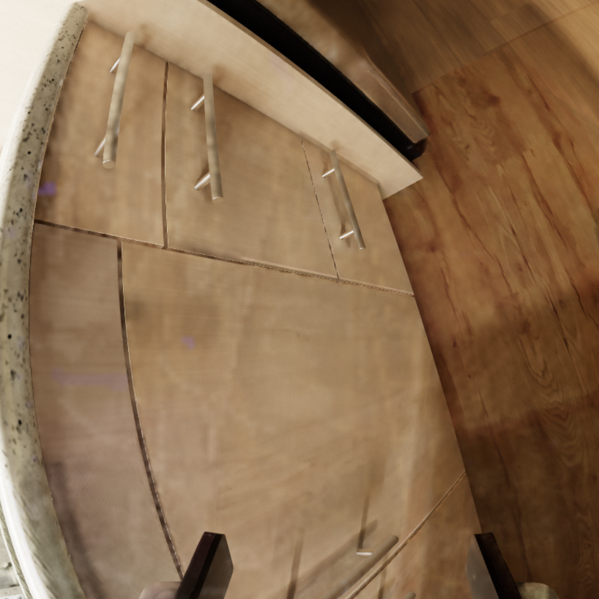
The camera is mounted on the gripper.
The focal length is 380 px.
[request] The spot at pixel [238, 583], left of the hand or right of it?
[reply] Left
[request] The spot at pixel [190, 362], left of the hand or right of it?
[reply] Left
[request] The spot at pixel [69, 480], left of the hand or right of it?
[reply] Left
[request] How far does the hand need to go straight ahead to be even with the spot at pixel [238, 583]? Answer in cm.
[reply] Approximately 9.8 cm
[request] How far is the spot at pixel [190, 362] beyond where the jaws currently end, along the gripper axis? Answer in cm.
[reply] Approximately 18.5 cm
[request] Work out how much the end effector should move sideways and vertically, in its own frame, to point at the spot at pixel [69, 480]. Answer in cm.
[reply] Left 18.4 cm, then down 4.3 cm
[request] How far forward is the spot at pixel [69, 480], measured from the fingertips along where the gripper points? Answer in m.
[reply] Approximately 0.050 m
